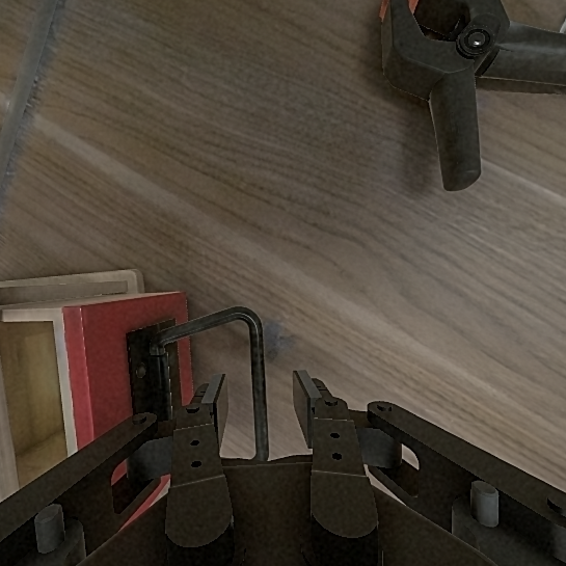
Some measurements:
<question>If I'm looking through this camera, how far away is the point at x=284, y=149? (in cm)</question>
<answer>18.8</answer>
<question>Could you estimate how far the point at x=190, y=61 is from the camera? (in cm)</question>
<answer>19.5</answer>
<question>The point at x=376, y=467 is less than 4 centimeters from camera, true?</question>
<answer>Nope.</answer>
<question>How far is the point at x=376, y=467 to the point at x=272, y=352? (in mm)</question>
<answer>105</answer>
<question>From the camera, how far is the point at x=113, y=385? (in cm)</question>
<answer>11.8</answer>
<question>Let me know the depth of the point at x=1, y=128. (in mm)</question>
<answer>220</answer>
